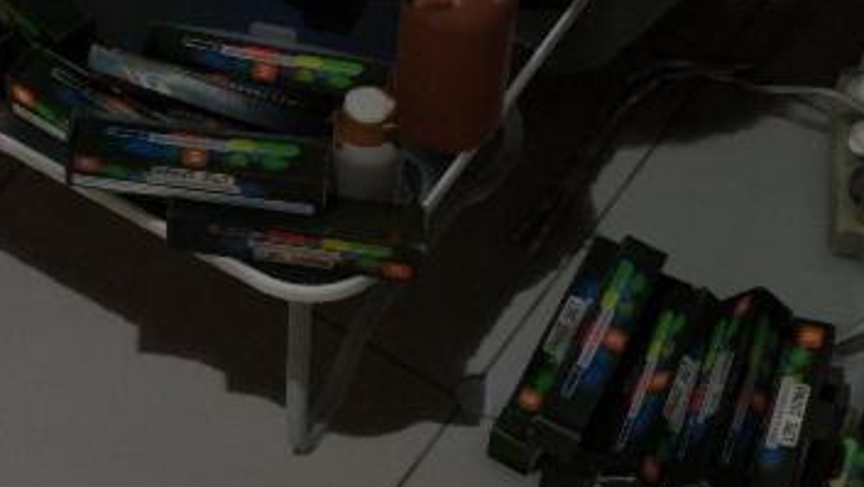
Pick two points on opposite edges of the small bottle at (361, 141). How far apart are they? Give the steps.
Physical size ~ 5.3 cm
Edges: (325, 136), (405, 147)
Size in the image = sqrt((405 - 325)**2 + (147 - 136)**2) = 81 px
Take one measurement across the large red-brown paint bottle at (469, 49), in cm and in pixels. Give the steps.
Physical size ~ 7.7 cm
Edges: (396, 42), (511, 53)
Size in the image = sqrt((511 - 396)**2 + (53 - 42)**2) = 116 px
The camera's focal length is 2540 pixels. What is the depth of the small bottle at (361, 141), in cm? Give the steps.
Distance from the camera = focal length * physical size / size in the image = 2540 * 5.3 / 81 = 166.2 cm
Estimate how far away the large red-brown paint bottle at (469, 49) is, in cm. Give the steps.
Distance from the camera = focal length * physical size / size in the image = 2540 * 7.7 / 116 = 168.6 cm
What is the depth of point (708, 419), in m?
1.78
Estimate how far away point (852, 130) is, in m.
2.04
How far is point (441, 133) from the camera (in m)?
1.75
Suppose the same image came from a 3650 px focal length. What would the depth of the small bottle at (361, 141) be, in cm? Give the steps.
Distance from the camera = focal length * physical size / size in the image = 3650 * 5.3 / 81 = 238.8 cm
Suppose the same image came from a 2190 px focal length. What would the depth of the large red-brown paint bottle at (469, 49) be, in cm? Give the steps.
Distance from the camera = focal length * physical size / size in the image = 2190 * 7.7 / 116 = 145.4 cm
